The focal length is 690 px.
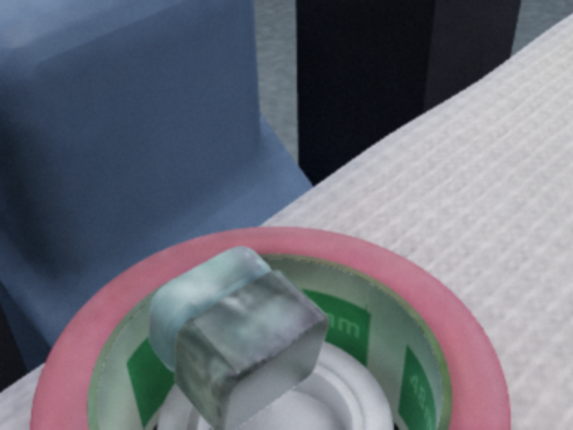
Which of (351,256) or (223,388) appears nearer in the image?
(223,388)

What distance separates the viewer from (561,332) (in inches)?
8.61

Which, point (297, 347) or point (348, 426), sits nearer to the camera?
point (297, 347)

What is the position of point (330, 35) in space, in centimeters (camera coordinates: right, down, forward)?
(3.8, -15.5, 59.4)

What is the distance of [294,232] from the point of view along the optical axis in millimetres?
190

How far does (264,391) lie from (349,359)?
0.043m

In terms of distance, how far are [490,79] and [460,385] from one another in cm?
23.2

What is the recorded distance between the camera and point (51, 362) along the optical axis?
156 millimetres

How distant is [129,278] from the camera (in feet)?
0.581

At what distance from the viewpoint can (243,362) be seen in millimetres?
142

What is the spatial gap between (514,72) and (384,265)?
21.3 centimetres

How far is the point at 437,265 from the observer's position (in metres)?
0.243

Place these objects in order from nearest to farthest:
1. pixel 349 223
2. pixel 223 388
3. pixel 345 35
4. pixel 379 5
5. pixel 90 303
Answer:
pixel 223 388, pixel 90 303, pixel 349 223, pixel 379 5, pixel 345 35

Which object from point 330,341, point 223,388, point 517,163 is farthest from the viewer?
point 517,163

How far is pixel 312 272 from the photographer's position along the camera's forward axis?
183 millimetres

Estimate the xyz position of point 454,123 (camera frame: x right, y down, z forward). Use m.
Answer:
(0.076, -0.042, 0.315)

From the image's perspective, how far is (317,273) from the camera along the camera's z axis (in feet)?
0.599

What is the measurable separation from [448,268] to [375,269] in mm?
72

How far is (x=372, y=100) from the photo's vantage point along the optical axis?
1.957ft

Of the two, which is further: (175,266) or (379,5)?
(379,5)

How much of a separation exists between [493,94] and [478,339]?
204 mm

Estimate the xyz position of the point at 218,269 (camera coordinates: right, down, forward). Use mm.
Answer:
(-16, 13, 158)

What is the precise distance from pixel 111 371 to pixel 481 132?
0.210 meters
